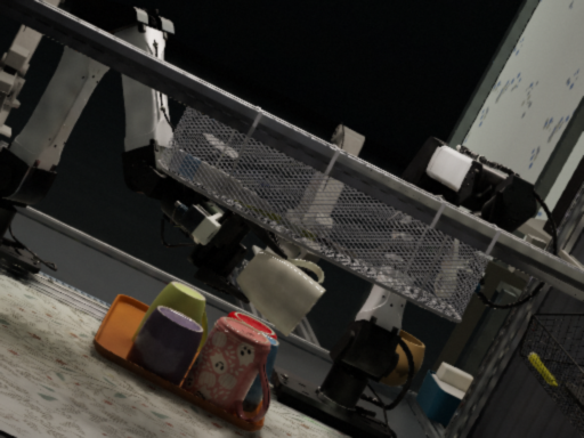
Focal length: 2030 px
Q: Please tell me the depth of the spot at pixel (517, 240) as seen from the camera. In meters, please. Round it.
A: 2.3
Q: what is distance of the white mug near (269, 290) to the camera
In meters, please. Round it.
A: 2.7
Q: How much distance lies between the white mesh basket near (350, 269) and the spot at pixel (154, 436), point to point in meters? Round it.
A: 0.4
